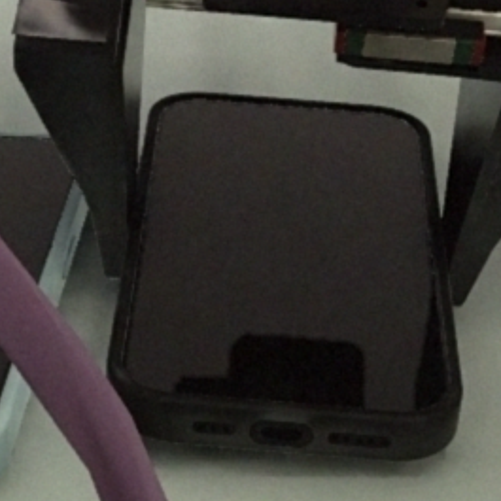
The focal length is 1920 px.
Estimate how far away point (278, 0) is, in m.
0.391
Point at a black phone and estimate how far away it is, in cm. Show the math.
Position in the image: (299, 288)
Edges: (122, 261), (449, 288)
Span in pixels = √((449 - 122)² + (288 - 261)²) = 328 px
Real span ≈ 7.5 cm
Depth = focal length × real span / span in pixels = 1920 × 7.5 / 328 = 43.9 cm
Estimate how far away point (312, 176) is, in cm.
48.6
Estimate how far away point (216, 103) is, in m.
0.521
